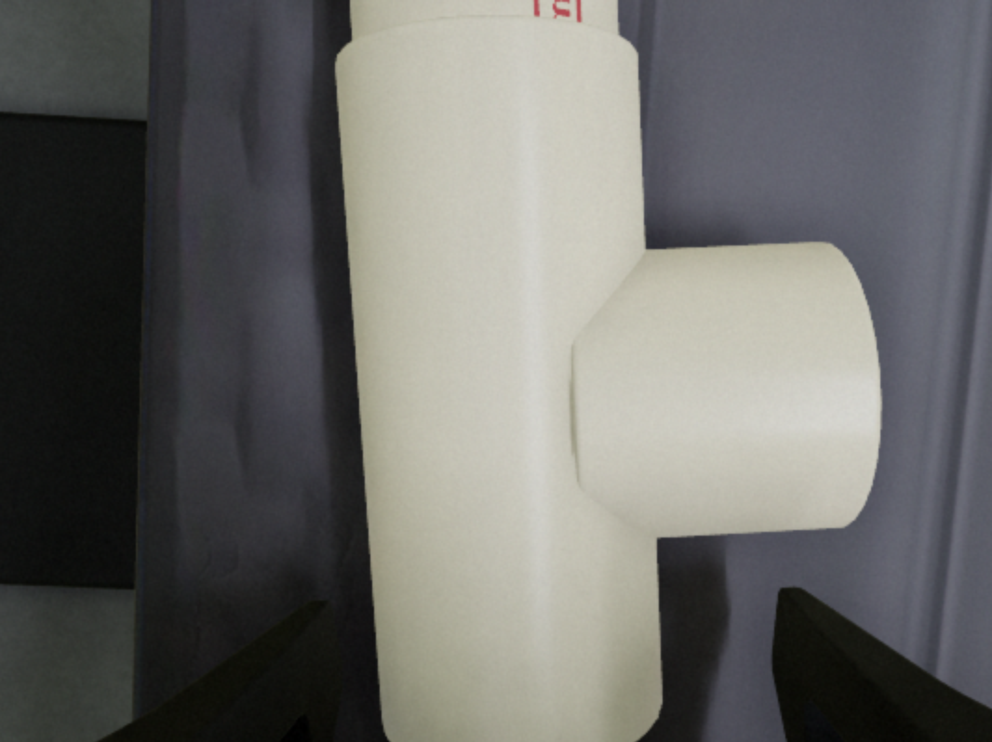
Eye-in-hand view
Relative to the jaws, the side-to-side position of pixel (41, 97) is 8 inches to the left.
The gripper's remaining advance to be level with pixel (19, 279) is 10 inches.
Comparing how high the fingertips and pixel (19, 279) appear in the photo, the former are lower.
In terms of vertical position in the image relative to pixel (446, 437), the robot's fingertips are further down.
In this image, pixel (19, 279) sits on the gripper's left.
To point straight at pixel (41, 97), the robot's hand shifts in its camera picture up.
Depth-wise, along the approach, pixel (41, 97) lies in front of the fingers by 11 inches.
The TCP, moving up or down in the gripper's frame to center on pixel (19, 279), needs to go 1 inch down.
